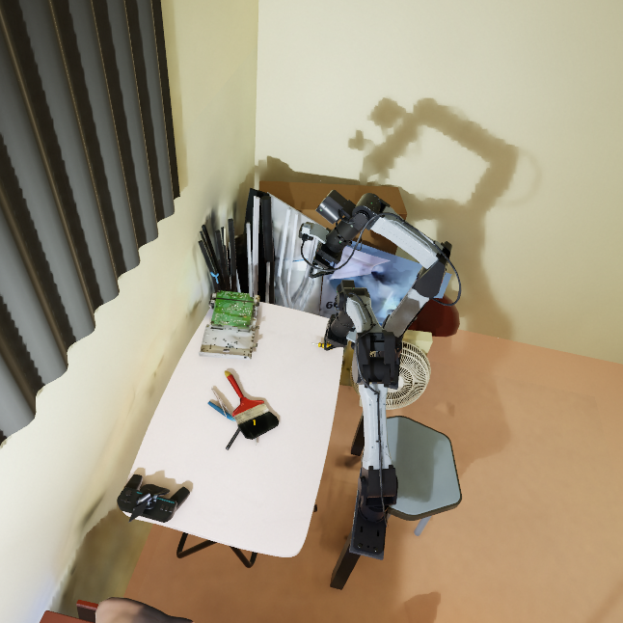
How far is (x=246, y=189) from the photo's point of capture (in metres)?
2.049

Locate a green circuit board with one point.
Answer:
(227,311)

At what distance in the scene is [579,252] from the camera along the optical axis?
210.2cm

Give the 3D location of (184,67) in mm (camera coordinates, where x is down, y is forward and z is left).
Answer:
(-587, 1174, 305)

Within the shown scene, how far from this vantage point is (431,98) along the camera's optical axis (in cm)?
176.5

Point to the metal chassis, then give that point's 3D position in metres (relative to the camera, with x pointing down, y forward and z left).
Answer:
(242, 343), at (0.098, 1.544, 0.214)

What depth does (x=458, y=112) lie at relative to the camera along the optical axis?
70.11 inches

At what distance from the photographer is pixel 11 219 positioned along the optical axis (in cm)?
67.9

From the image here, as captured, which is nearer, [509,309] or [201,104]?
[201,104]

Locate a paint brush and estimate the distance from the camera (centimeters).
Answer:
(261, 415), 139.9 centimeters

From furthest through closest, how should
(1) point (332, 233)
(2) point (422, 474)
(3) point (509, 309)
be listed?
1. (3) point (509, 309)
2. (2) point (422, 474)
3. (1) point (332, 233)

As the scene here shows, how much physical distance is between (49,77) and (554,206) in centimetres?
186.0

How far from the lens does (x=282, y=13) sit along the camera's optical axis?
1.658 meters

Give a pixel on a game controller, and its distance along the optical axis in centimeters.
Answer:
(143,502), 116.2 centimeters

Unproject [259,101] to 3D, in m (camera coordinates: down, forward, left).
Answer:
(-0.814, 1.895, 0.200)

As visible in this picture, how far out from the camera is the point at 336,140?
1.949m

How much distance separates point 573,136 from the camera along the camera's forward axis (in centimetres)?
176.5

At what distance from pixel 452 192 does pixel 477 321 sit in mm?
769

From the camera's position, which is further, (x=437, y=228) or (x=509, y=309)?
(x=509, y=309)

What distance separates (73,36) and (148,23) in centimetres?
22.5

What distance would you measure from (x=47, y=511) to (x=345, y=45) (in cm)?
162.3
